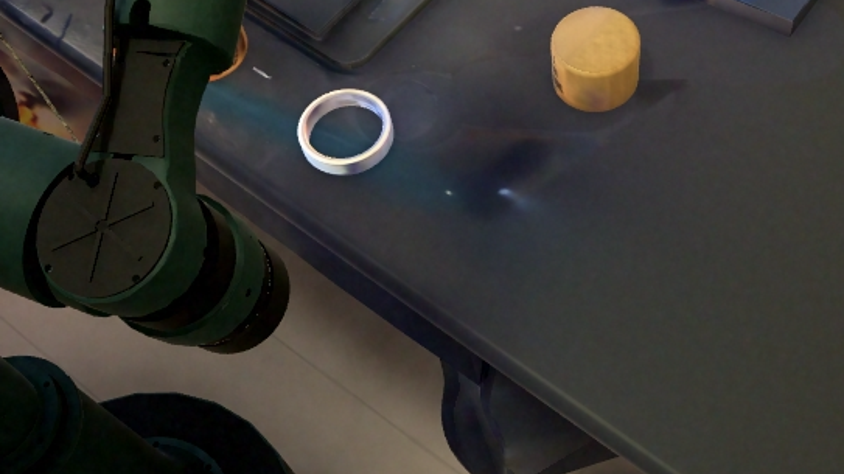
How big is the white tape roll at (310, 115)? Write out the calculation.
True size ≈ 9.5 cm
Edges: (298, 132), (393, 132)
Size in the image = 393 − 298 = 95 px
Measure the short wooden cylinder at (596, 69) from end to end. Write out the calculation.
True size ≈ 10.3 cm
Edges: (596, 6), (596, 111)
Size in the image = 111 − 6 = 105 px
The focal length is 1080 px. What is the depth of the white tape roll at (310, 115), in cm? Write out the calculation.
Distance from the camera = focal length × true size ÷ size in the image = 1080 × 9.5 ÷ 95 = 108.0 cm
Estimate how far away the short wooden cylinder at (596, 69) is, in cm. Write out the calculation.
Distance from the camera = focal length × true size ÷ size in the image = 1080 × 10.3 ÷ 105 = 105.9 cm
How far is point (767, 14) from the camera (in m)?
1.104
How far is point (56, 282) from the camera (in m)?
0.516
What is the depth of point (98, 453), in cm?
117.1
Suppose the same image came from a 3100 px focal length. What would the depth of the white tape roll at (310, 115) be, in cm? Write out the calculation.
Distance from the camera = focal length × true size ÷ size in the image = 3100 × 9.5 ÷ 95 = 310.0 cm
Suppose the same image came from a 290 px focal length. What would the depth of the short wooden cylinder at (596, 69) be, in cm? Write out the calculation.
Distance from the camera = focal length × true size ÷ size in the image = 290 × 10.3 ÷ 105 = 28.4 cm
